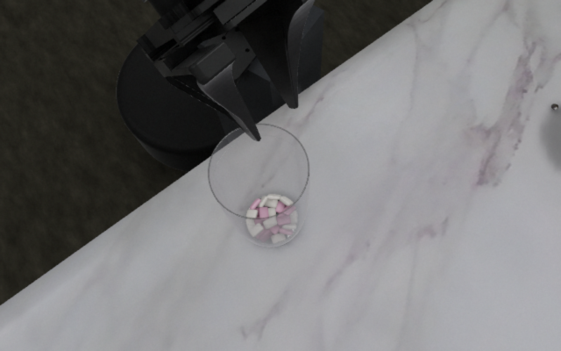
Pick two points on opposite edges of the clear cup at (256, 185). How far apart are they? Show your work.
Physical size: about 9.0 cm
Edges: (209, 185), (310, 185)
Size in the image = 310 - 209 = 101 px
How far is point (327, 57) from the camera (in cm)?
143.4
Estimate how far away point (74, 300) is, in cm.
47.5
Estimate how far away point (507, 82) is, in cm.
54.7
